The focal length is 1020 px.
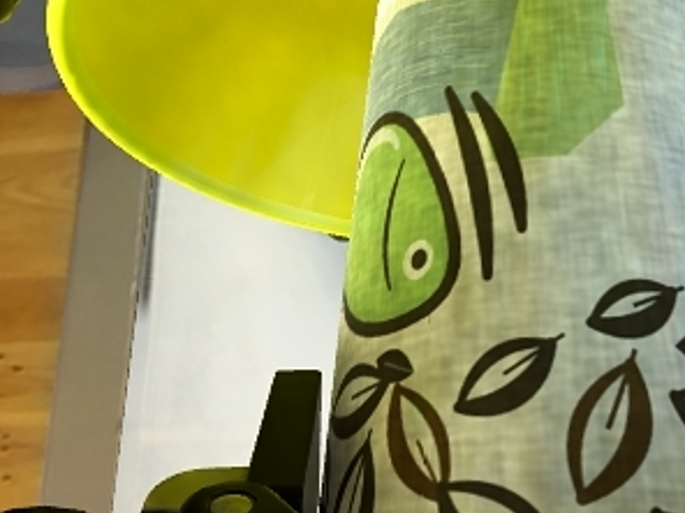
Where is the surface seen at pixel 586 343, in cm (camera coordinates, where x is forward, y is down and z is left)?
(12.3, 1.1, -3.0)

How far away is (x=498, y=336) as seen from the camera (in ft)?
0.416

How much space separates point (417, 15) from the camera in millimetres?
156

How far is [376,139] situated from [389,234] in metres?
0.019

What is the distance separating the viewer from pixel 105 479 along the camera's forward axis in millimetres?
1587

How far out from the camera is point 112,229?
1.707m

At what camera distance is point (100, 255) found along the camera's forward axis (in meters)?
1.698

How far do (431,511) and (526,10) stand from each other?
72mm

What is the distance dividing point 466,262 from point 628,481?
0.034 m

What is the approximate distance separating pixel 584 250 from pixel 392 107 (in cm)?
4.1

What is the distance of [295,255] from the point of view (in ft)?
5.316

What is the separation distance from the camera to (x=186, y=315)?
64.41 inches

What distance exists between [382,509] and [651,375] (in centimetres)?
3.7

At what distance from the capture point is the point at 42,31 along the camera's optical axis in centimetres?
149.9

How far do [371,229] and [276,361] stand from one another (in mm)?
1442

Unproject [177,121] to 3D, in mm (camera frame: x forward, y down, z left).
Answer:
(198, -26, 32)

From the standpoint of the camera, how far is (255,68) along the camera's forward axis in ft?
0.694

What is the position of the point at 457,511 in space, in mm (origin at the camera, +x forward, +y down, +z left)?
(121, 30, -14)
